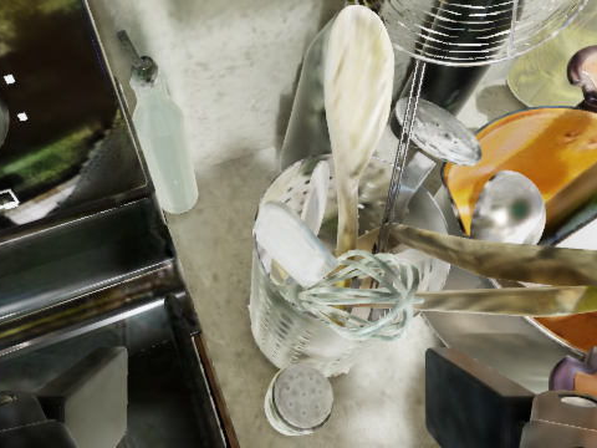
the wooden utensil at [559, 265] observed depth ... 16.5 cm
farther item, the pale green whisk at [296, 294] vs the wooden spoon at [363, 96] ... the pale green whisk
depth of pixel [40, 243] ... 32.8 cm
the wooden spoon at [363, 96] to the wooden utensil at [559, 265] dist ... 11.4 cm
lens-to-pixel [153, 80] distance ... 31.7 cm
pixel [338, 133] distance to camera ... 25.2 cm
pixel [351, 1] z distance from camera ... 30.9 cm
